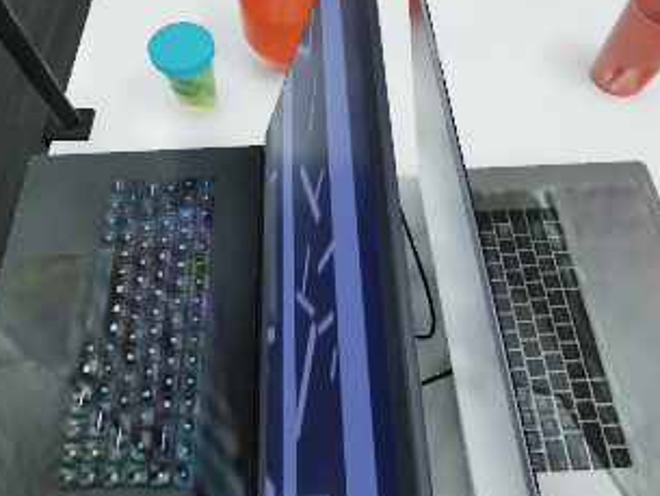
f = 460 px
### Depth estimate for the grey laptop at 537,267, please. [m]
0.475 metres

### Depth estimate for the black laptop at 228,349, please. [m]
0.412 metres

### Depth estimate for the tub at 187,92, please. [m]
0.536 metres

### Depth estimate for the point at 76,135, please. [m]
0.546 metres

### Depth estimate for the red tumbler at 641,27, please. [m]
0.527 metres

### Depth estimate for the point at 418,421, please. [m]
0.160 metres

